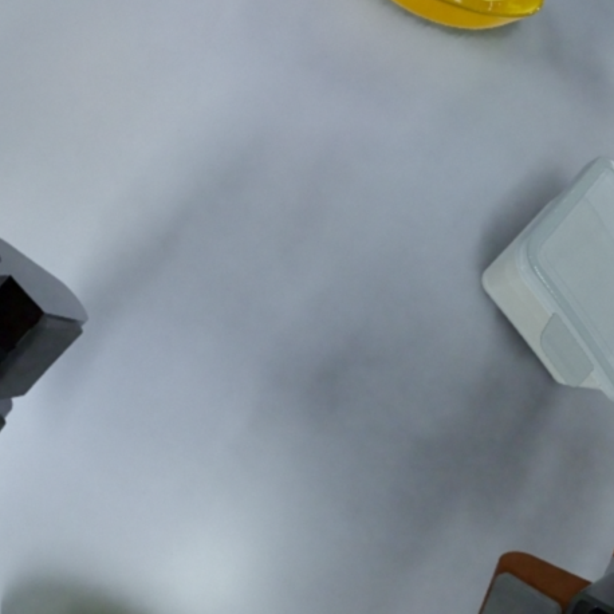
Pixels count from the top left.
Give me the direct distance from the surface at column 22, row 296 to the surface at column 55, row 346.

1.9 cm

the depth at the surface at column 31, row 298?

7.0 cm

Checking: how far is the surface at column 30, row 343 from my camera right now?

7.2 cm

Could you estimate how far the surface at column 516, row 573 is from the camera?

8.5 cm

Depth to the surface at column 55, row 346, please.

8.4 cm

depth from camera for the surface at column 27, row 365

7.7 cm

